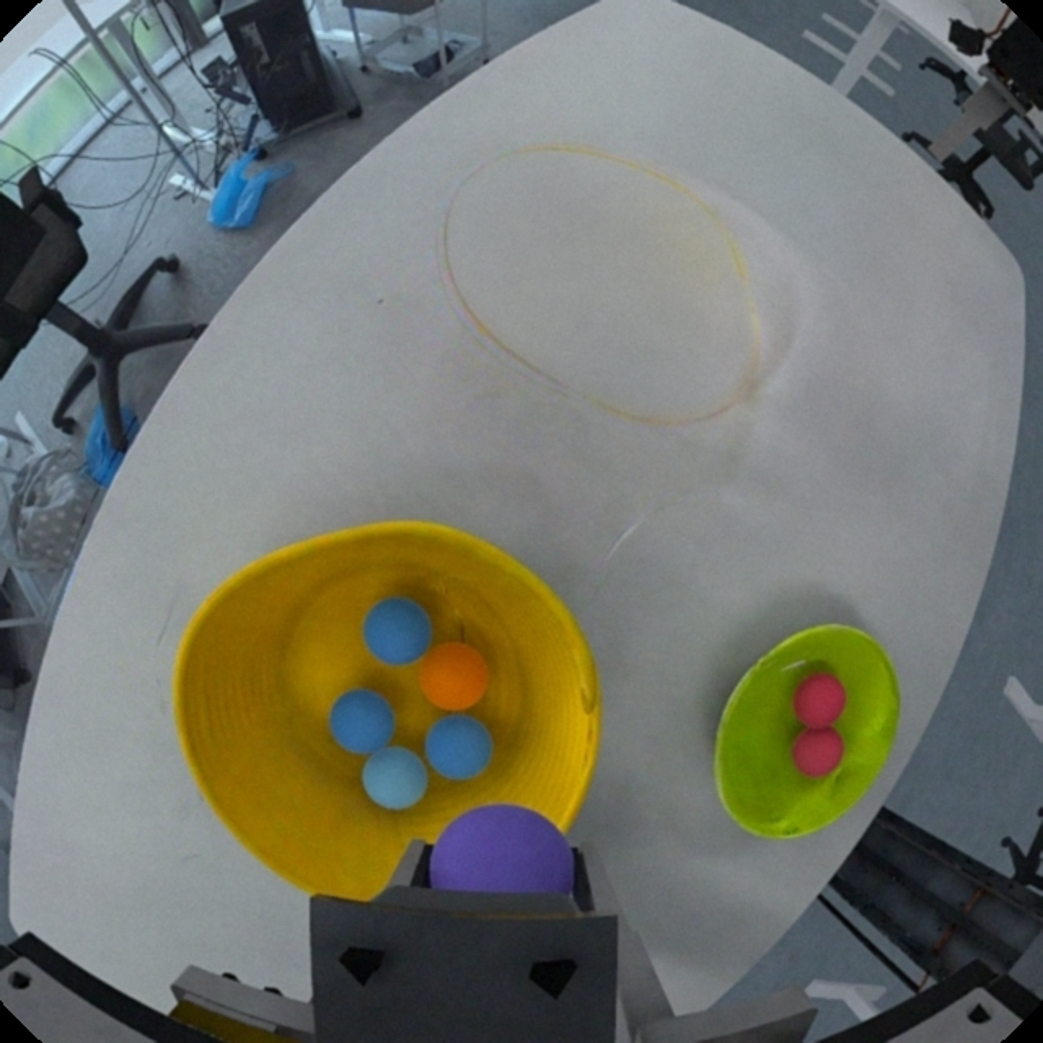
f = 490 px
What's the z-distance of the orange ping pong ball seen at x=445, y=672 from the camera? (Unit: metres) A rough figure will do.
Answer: 0.25 m
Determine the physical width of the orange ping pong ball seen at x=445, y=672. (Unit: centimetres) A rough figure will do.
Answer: 4 cm
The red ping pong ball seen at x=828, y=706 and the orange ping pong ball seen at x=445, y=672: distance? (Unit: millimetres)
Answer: 246 mm
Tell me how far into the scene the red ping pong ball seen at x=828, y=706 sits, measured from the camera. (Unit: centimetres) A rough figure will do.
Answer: 26 cm
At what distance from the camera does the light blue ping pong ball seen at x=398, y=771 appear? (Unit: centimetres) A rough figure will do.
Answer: 25 cm
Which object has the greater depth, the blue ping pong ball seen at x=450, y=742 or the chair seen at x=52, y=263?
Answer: the chair
